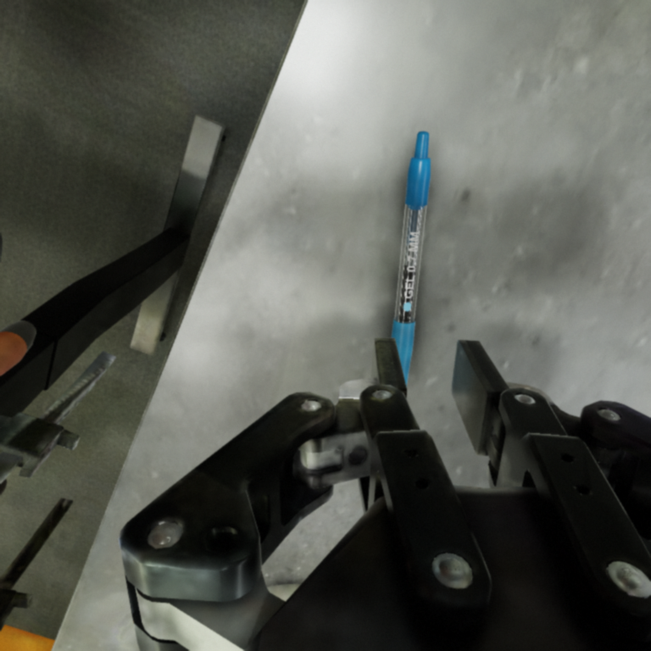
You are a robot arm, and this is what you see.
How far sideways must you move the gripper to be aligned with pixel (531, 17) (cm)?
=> Right: 4.9 cm.
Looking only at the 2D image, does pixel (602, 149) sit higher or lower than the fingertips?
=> Higher.
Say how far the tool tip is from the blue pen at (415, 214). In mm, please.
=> 81 mm.
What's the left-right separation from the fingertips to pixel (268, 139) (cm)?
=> Left: 6.4 cm.
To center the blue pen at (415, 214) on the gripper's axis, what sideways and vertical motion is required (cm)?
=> Right: 0.4 cm; up: 4.1 cm.
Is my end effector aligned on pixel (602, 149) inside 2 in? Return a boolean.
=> False
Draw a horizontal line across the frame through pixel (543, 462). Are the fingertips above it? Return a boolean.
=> True.
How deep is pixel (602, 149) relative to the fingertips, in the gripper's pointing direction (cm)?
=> 8.6 cm.
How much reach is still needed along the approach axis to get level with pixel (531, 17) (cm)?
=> 8.5 cm.
